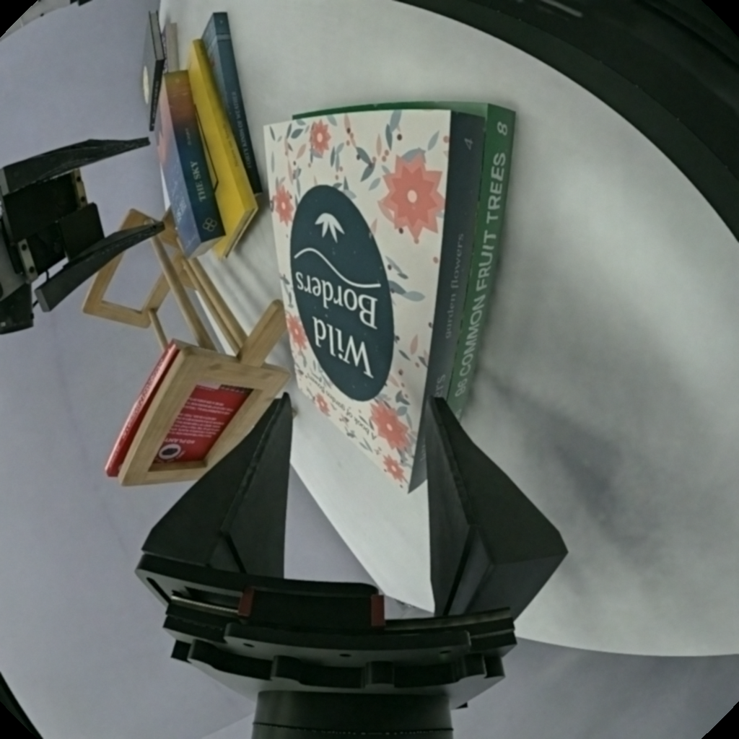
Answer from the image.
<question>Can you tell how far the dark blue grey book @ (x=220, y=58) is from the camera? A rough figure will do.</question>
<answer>20 centimeters</answer>
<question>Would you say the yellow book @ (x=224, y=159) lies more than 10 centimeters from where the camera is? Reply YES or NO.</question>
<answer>YES</answer>
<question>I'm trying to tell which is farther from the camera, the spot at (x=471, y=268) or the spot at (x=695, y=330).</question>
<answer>the spot at (x=471, y=268)</answer>
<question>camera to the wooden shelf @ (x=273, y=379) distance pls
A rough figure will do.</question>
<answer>36 centimeters</answer>
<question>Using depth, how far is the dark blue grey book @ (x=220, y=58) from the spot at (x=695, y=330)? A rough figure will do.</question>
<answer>38 centimeters</answer>
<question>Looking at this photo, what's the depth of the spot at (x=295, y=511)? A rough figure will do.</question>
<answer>64 centimeters</answer>
